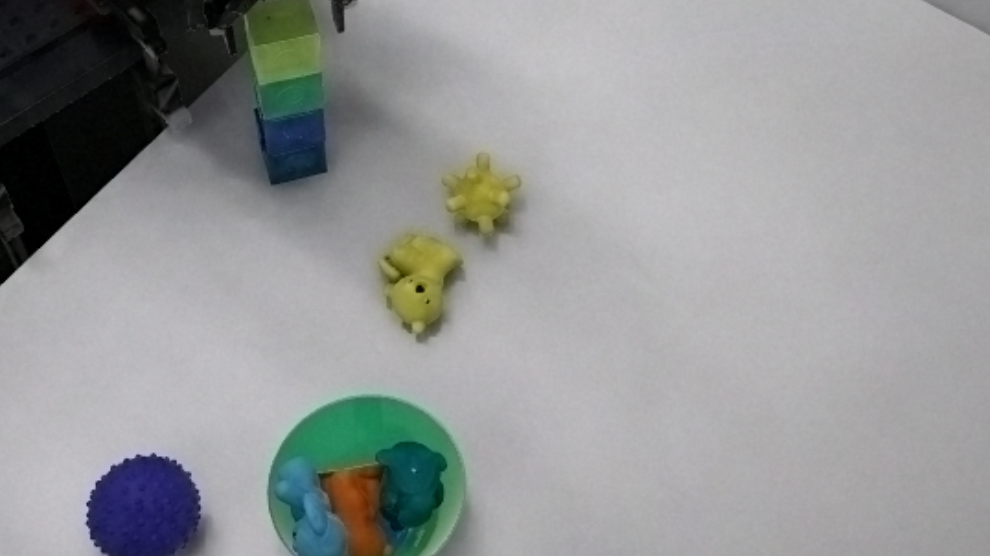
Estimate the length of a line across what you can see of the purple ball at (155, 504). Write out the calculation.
True size ≈ 8.3 cm
Edge pixels: (90, 534), (194, 487)
Size in pixels = √((194 - 90)² + (534 - 487)²) = 114 px
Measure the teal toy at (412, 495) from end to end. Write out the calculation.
True size ≈ 6.4 cm
Edge pixels: (409, 441), (415, 526)
Size in pixels = √((415 - 409)² + (526 - 441)²) = 85 px
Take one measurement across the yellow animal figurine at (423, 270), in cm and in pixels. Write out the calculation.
True size ≈ 7.2 cm
Edge pixels: (392, 303), (448, 246)
Size in pixels = √((448 - 392)² + (303 - 246)²) = 80 px
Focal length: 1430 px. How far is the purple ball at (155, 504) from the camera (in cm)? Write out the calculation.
Depth = focal length × true size / size in pixels = 1430 × 8.3 / 114 = 104.1 cm
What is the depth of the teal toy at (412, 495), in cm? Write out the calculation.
Depth = focal length × true size / size in pixels = 1430 × 6.4 / 85 = 107.7 cm
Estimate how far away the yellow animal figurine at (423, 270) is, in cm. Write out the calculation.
Depth = focal length × true size / size in pixels = 1430 × 7.2 / 80 = 128.7 cm
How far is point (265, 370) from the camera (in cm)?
123.6
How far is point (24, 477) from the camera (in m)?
1.17
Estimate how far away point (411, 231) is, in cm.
132.6
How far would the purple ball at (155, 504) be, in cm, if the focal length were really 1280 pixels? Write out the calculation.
Depth = focal length × true size / size in pixels = 1280 × 8.3 / 114 = 93.2 cm
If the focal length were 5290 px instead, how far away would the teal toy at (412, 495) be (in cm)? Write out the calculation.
Depth = focal length × true size / size in pixels = 5290 × 6.4 / 85 = 398.3 cm
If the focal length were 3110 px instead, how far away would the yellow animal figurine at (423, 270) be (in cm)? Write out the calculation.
Depth = focal length × true size / size in pixels = 3110 × 7.2 / 80 = 279.9 cm
